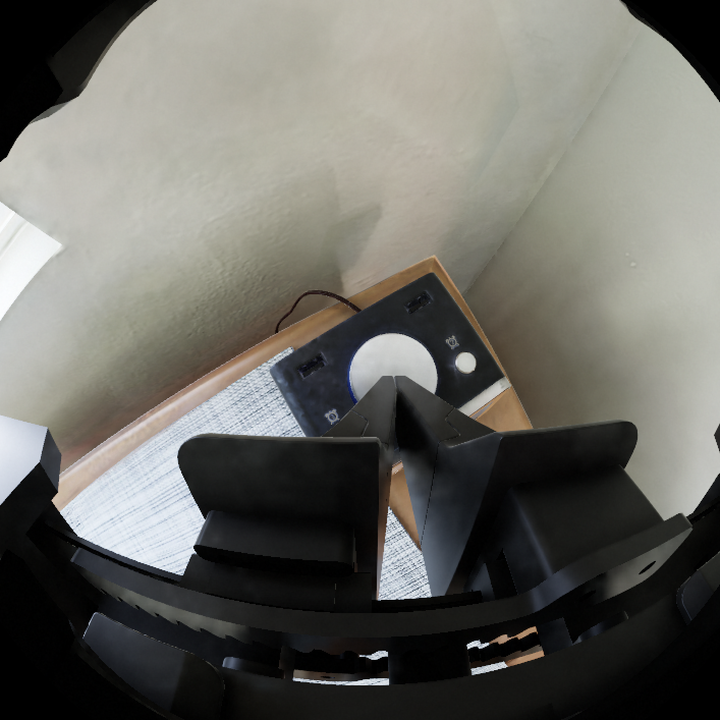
> I'm checking: the spot at pixel (496, 65) further than 0.3 metres from the camera?
No.
> how far away is the spot at pixel (627, 173) from the camera in this shot
0.196 metres or so.
> What's the depth to the spot at pixel (672, 375)?
Roughly 0.244 metres.
> In this picture, how far from the camera is the spot at pixel (530, 567)?
The depth is 0.028 metres.
